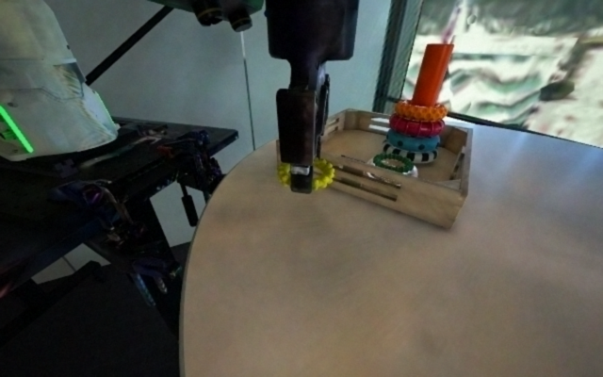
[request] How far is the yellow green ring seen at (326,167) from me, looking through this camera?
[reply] 0.263 m
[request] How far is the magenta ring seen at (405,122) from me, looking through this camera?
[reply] 0.395 m
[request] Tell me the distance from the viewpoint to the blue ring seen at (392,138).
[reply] 0.423 m
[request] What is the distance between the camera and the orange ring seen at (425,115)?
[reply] 0.374 m
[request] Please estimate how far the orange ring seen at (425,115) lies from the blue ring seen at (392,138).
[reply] 0.066 m
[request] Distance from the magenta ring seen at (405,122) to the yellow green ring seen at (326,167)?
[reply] 0.224 m
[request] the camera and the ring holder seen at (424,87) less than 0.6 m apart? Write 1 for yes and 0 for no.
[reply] 1
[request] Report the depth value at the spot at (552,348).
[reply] 0.170 m
